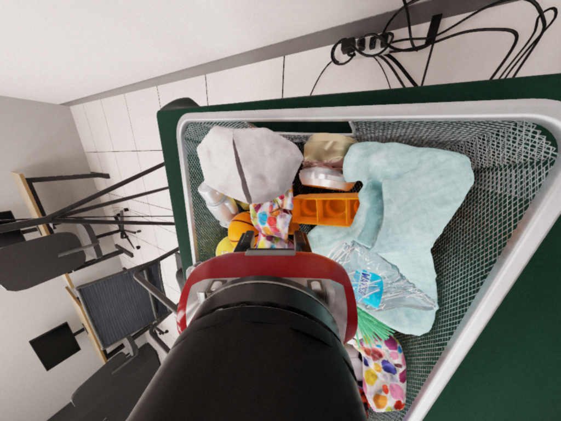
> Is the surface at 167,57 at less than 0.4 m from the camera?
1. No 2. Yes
1
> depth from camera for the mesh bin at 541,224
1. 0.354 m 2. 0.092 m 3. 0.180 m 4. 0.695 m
2
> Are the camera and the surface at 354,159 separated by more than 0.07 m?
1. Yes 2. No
1
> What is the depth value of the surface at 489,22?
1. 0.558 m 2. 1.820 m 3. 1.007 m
1
